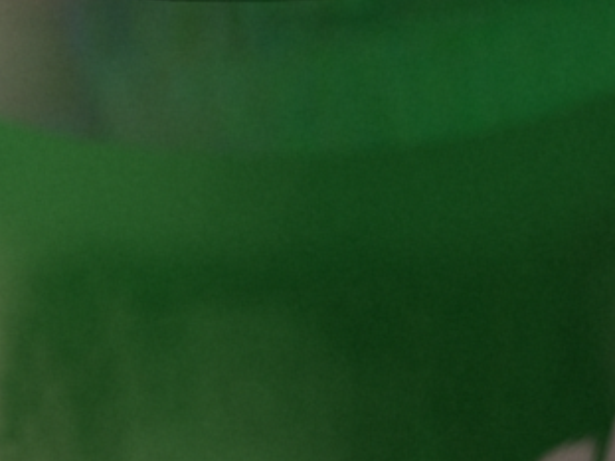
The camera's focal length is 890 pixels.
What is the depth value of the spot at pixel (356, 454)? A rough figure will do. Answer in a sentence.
The camera is separated from the spot at pixel (356, 454) by 5 cm.
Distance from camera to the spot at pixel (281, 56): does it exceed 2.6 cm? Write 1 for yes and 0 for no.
1
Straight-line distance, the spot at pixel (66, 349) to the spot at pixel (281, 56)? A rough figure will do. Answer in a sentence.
The vector from the spot at pixel (66, 349) to the spot at pixel (281, 56) has a length of 2 cm.
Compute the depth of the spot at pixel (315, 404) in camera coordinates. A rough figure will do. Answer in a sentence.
The spot at pixel (315, 404) has a depth from the camera of 5 cm.
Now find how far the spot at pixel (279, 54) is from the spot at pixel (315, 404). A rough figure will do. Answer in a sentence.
The estimated distance from the spot at pixel (279, 54) to the spot at pixel (315, 404) is 2 cm.
